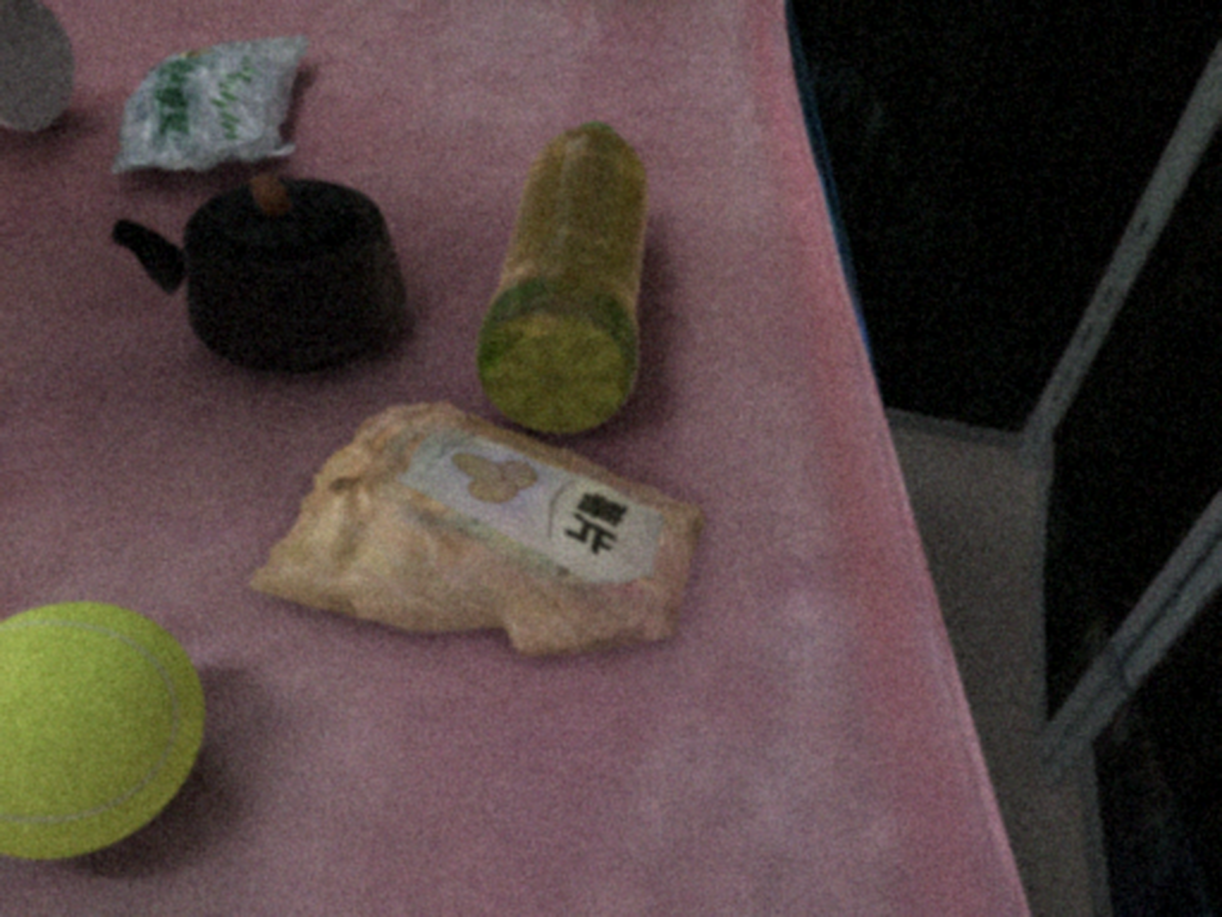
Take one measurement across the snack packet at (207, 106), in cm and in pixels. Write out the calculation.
True span ~ 9.6 cm
Endpoints: (124, 115), (288, 99)
Span in pixels = sqrt((288 - 124)**2 + (115 - 99)**2) = 165 px
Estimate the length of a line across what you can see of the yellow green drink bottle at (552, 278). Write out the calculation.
True span ~ 6.0 cm
Endpoints: (501, 275), (639, 283)
Span in pixels = sqrt((639 - 501)**2 + (283 - 275)**2) = 138 px
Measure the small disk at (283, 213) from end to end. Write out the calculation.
True span ~ 6.0 cm
Endpoints: (208, 213), (352, 213)
Span in pixels = 352 - 208 = 144 px
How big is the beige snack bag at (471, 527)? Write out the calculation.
True span ~ 14.2 cm
Endpoints: (315, 487), (687, 584)
Span in pixels = sqrt((687 - 315)**2 + (584 - 487)**2) = 384 px
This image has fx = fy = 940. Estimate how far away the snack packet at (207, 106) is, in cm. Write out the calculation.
Distance from the camera = focal length * true span / span in pixels = 940 * 9.6 / 165 = 54.7 cm
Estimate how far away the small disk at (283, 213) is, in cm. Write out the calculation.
Distance from the camera = focal length * true span / span in pixels = 940 * 6.0 / 144 = 39.2 cm
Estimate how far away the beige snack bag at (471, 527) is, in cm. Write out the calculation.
Distance from the camera = focal length * true span / span in pixels = 940 * 14.2 / 384 = 34.8 cm
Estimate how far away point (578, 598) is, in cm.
32.5
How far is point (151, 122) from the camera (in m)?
0.531
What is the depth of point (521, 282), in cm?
37.2
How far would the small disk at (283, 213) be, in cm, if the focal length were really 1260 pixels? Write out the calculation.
Distance from the camera = focal length * true span / span in pixels = 1260 * 6.0 / 144 = 52.5 cm
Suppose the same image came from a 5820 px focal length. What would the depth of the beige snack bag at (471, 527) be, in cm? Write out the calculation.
Distance from the camera = focal length * true span / span in pixels = 5820 * 14.2 / 384 = 215.2 cm
